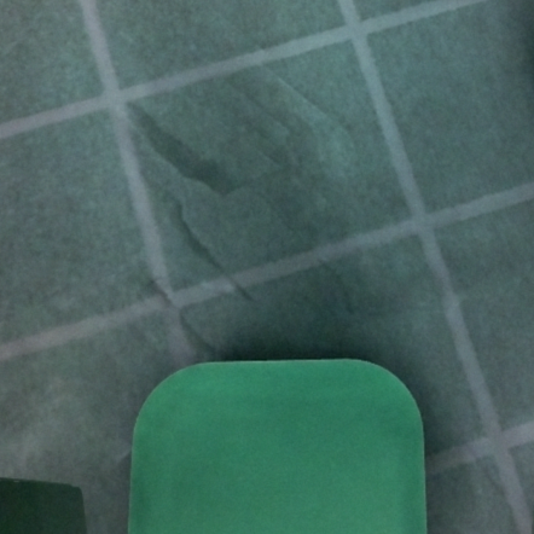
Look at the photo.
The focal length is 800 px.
| gripper-frame vertical shift to point (242,313) | Up: 1.5 cm. |
| sideways and up-down gripper shift to point (360,160) | Right: 0.8 cm, up: 3.7 cm. |
| L/R offset from the fingertips to point (242,313) | Left: 1.2 cm. |
